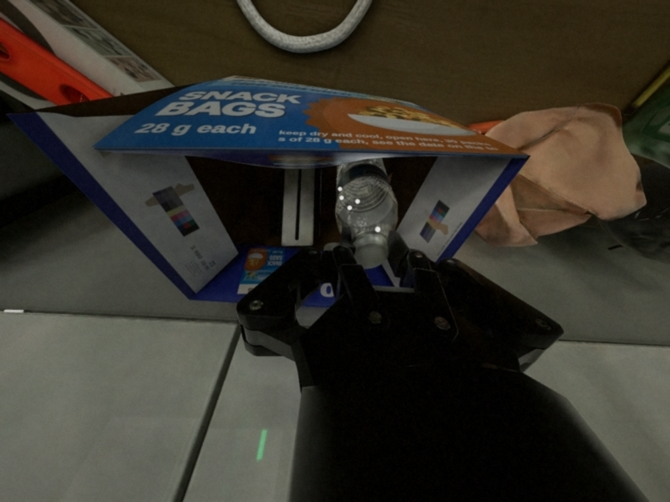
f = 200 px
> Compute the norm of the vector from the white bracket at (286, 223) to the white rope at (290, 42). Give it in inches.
8.1 inches
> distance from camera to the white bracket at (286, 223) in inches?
10.6 inches
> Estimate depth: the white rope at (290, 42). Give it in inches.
9.1 inches
